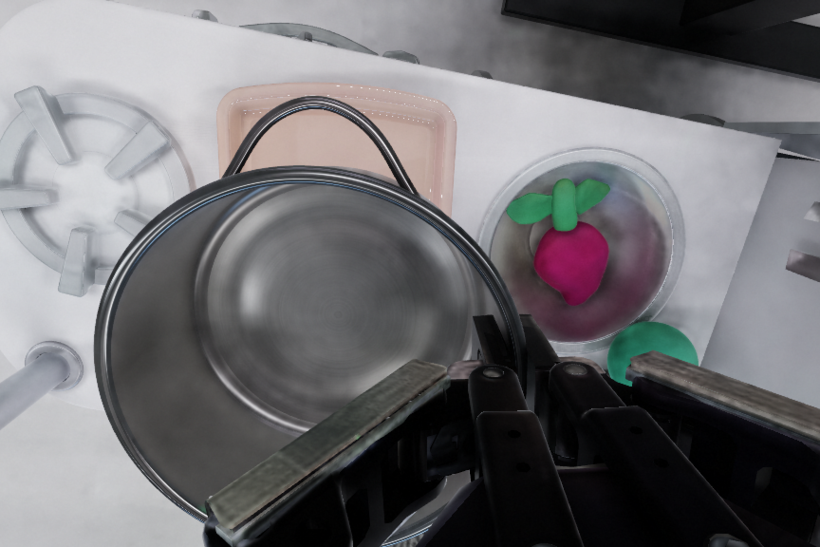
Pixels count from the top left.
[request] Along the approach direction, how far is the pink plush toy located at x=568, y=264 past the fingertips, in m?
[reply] 0.237 m.
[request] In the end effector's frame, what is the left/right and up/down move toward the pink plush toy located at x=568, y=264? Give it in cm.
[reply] 10.2 cm to the right and 4.9 cm down.
